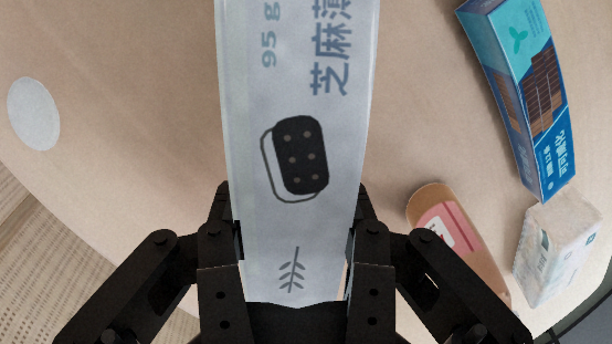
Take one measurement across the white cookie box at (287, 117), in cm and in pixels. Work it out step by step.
True size ≈ 4.4 cm
Opposite edges: (220, 117), (370, 117)
Size in pixels = 370 − 220 = 150 px
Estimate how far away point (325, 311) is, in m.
0.072
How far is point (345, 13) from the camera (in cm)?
7.1
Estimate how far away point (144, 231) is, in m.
0.277
